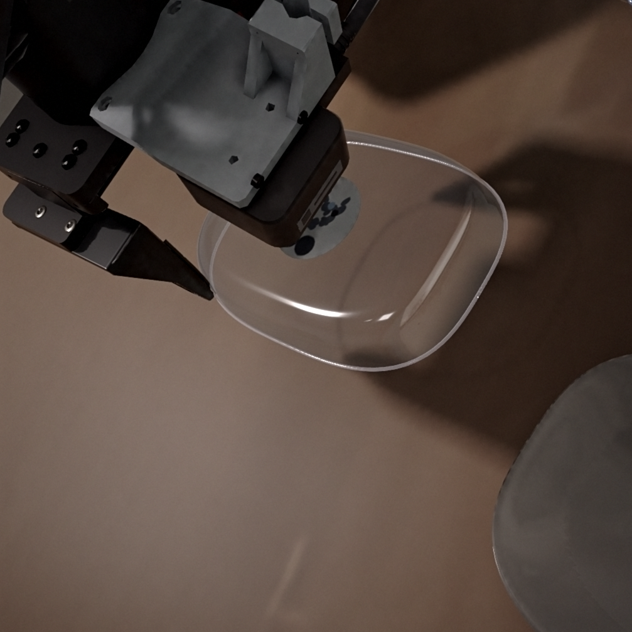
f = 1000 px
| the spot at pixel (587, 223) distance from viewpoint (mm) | 405 |
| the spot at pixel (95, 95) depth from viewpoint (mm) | 329 |
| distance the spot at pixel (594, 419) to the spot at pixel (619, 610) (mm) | 52 |
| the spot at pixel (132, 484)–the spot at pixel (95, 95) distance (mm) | 209 |
